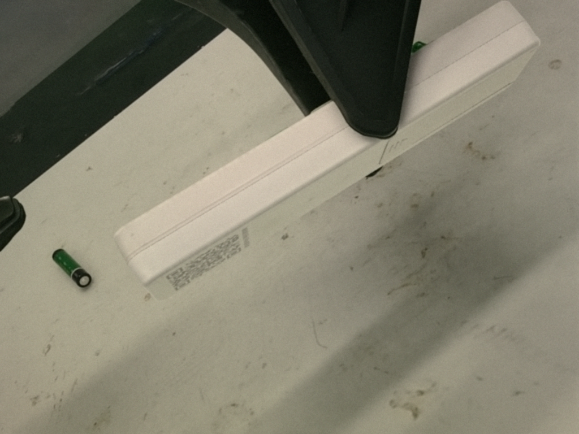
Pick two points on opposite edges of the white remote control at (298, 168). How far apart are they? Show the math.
True span ~ 14.7 cm
Endpoints: (131, 270), (531, 28)
Span in the image = sqrt((531 - 131)**2 + (270 - 28)**2) = 468 px
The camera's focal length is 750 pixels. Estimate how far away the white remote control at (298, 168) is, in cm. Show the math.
Depth = focal length * true span / span in the image = 750 * 14.7 / 468 = 23.6 cm
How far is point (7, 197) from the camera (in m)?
0.307
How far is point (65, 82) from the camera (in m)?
0.662
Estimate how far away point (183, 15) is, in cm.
62.1
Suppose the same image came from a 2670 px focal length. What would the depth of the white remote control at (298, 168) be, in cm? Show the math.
Depth = focal length * true span / span in the image = 2670 * 14.7 / 468 = 83.9 cm
